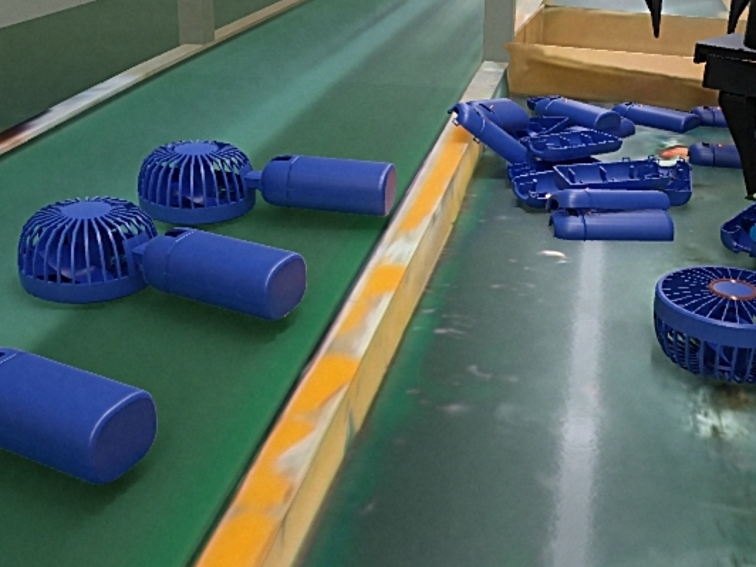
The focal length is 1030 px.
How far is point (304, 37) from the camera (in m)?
1.393
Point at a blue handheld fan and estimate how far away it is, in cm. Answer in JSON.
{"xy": [53, 405], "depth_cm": 42.3}
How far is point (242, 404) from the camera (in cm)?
50.2
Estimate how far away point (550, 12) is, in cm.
148.1
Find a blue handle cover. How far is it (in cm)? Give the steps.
Location: (593, 201)
Opposite edges: (547, 201), (669, 201)
Size in pixels = 669 − 547 = 122 px
Real size ≈ 9.5 cm
Depth = focal length × real size ÷ size in pixels = 1030 × 9.5 ÷ 122 = 80.2 cm
